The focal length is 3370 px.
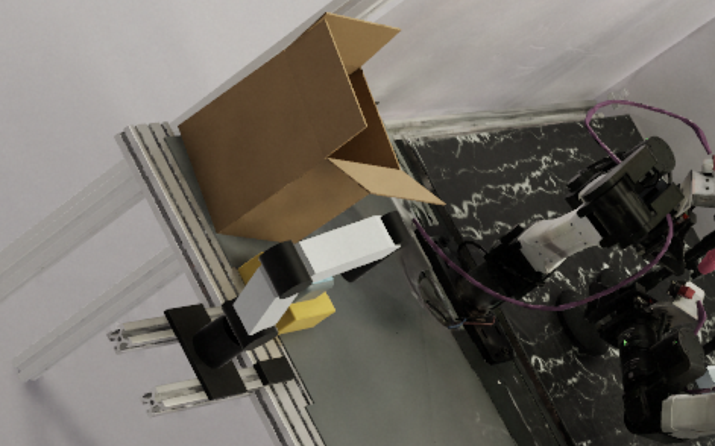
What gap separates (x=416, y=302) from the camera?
4.713 metres

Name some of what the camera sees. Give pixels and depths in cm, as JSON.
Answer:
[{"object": "cardboard carton", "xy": [275, 137], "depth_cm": 437.8}]

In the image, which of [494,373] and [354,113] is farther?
[494,373]

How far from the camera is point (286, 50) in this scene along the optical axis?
14.372 ft

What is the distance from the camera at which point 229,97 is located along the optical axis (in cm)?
443.2

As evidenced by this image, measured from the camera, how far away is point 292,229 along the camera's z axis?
450.4cm

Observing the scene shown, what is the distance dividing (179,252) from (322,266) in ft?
1.234

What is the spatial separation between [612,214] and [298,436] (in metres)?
0.539

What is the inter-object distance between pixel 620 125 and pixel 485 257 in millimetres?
798

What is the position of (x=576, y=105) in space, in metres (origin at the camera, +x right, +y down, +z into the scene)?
(0.355, -0.191, 5.476)

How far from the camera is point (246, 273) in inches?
173.49

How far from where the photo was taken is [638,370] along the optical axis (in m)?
4.833

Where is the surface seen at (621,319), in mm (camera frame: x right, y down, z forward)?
(383, 140, 4893)

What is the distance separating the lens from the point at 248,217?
14.476 ft

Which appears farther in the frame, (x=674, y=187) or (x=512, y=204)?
(x=512, y=204)

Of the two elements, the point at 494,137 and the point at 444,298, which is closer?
the point at 444,298

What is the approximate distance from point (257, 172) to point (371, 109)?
19.9 centimetres

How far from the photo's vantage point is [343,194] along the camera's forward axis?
4456 mm
